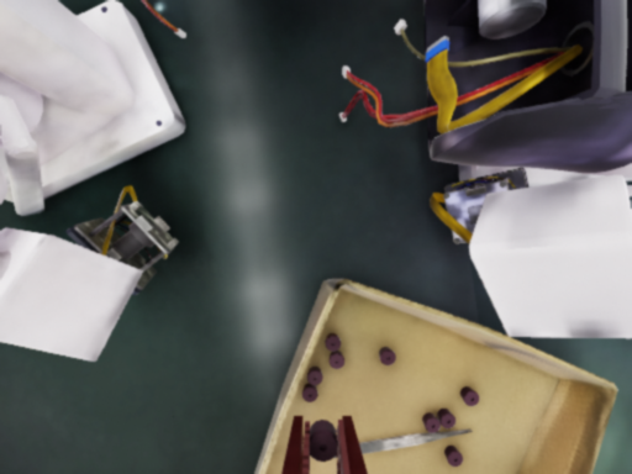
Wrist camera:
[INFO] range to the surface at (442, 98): 15.3 cm
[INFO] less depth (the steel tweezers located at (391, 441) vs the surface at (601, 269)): the surface at (601, 269)
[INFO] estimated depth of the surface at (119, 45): 24.2 cm
